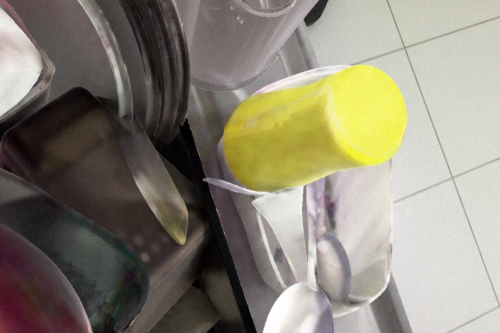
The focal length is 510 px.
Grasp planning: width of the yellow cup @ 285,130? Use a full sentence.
From the image, the width of the yellow cup @ 285,130 is estimated at 5.9 centimeters.
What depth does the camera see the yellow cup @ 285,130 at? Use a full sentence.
The estimated depth of the yellow cup @ 285,130 from the camera is 31.8 centimeters.
